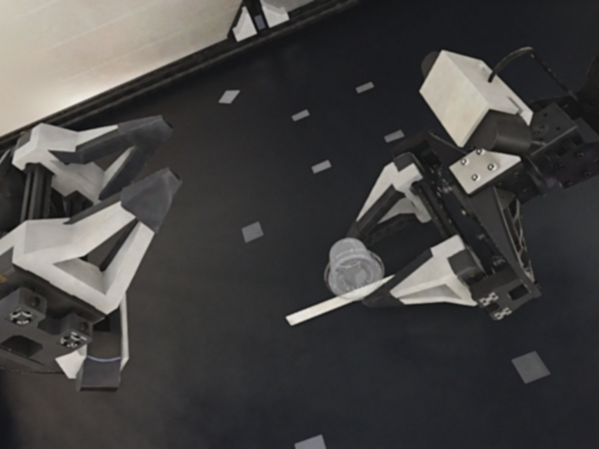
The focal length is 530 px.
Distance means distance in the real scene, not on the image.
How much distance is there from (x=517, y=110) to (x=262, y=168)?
1.074ft

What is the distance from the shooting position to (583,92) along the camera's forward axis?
0.365m

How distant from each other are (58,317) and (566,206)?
1.287 ft

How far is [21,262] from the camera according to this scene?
0.830 ft

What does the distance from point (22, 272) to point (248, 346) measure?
0.233 m

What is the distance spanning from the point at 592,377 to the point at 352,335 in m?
0.173

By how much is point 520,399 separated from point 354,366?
121mm

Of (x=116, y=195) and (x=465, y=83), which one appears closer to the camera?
(x=116, y=195)

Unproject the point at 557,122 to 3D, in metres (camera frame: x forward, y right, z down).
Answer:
(0.346, 0.167, -0.066)

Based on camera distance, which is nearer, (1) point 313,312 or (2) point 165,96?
(1) point 313,312

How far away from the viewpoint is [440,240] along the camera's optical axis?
0.461 metres

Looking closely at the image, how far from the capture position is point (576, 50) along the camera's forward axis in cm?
54.7

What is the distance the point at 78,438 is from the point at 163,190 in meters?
0.288

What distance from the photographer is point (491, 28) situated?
1.980ft

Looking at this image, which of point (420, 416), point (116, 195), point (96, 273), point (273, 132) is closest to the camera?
point (116, 195)

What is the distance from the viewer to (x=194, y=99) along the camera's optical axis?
2.252 ft

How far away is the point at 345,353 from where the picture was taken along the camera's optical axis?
0.426 m

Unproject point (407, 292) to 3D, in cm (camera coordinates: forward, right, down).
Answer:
(38.3, 7.8, 4.9)

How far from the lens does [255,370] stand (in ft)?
1.442

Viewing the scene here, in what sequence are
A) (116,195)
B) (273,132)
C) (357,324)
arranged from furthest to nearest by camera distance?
(273,132) > (357,324) > (116,195)

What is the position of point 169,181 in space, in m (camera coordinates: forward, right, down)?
(0.276, -0.067, -0.022)

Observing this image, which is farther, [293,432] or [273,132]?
[273,132]

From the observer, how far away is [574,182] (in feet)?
1.177
